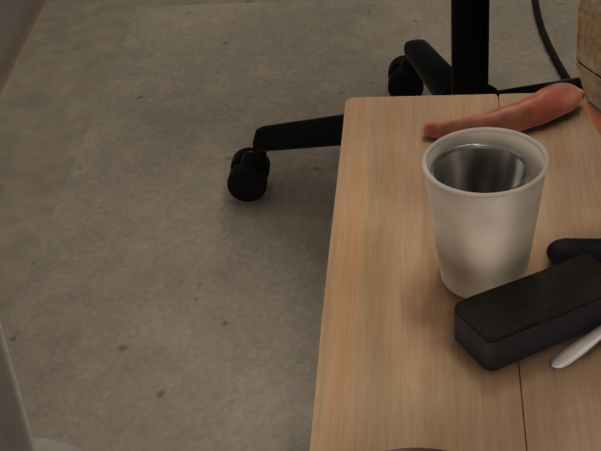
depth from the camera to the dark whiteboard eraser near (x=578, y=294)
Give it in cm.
around 90.2 centimetres
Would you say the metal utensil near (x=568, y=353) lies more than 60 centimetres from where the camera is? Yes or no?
yes
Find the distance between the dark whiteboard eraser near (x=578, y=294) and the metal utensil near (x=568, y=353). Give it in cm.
around 4.3 centimetres
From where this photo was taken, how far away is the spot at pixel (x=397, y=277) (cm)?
around 98.8 centimetres
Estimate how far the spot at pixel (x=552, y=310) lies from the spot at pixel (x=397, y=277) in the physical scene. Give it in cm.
around 14.3 centimetres
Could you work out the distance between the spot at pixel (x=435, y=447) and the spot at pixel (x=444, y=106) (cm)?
around 45.6 centimetres
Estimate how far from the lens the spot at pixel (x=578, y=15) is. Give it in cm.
around 89.5 centimetres
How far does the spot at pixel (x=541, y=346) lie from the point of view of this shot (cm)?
around 89.9 centimetres
